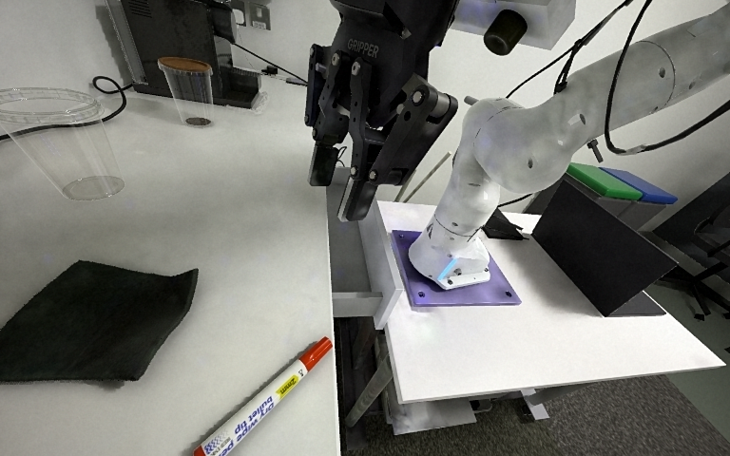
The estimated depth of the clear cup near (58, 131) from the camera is 0.301 meters.
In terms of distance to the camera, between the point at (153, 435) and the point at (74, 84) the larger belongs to the point at (74, 84).
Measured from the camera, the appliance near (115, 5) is 0.583 meters away.
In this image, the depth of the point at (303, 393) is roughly 0.241 meters.
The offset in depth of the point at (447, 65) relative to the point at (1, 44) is 0.851 meters.
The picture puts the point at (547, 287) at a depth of 0.703 meters.
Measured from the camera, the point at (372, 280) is 0.581 meters away.
